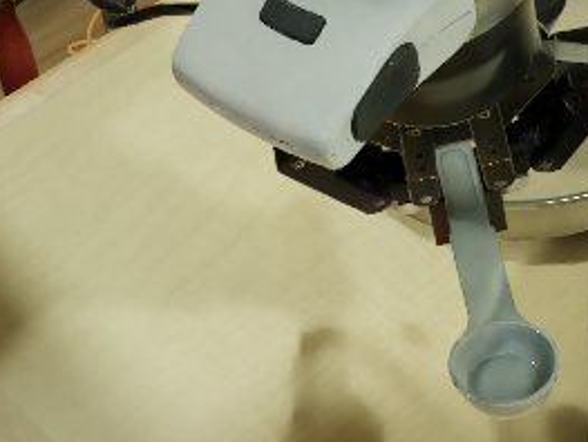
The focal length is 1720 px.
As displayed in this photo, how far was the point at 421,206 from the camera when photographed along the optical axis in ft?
2.202

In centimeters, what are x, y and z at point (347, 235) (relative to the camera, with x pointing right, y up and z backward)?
(2.7, -0.7, -87.4)

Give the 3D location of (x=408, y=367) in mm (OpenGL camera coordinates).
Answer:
(54, -69, -817)

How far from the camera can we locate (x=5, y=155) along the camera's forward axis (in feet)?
3.048

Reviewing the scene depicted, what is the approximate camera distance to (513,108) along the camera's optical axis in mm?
625

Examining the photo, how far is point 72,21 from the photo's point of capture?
2.157 meters

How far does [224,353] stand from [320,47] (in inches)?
13.62

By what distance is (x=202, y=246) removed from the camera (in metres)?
0.876

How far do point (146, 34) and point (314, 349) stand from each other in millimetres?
248

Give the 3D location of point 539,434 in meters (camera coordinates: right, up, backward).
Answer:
(0.112, -0.097, -0.787)

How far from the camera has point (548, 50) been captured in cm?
61.8

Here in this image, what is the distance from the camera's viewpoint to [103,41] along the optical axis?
984 mm

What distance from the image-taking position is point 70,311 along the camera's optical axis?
0.855 metres

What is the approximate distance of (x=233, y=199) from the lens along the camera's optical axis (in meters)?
0.895
